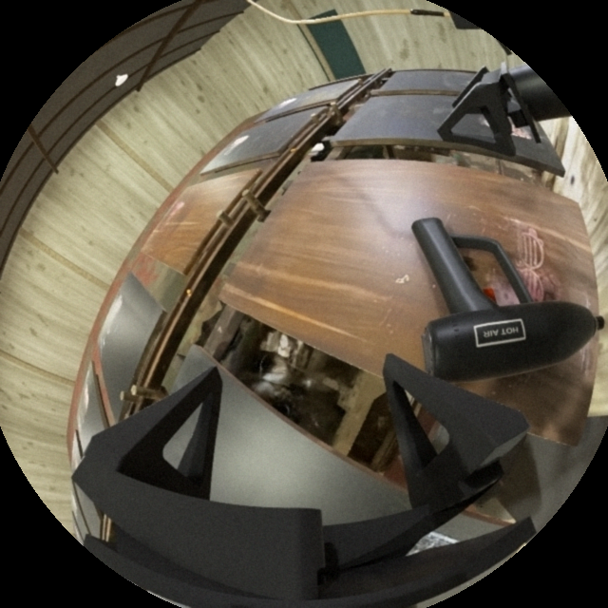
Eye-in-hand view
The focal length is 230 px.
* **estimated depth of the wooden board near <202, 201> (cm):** 71.4
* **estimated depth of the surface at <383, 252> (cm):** 30.2
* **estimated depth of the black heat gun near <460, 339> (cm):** 15.5
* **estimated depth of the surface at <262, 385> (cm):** 74.7
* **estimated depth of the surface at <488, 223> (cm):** 23.9
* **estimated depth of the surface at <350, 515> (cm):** 17.2
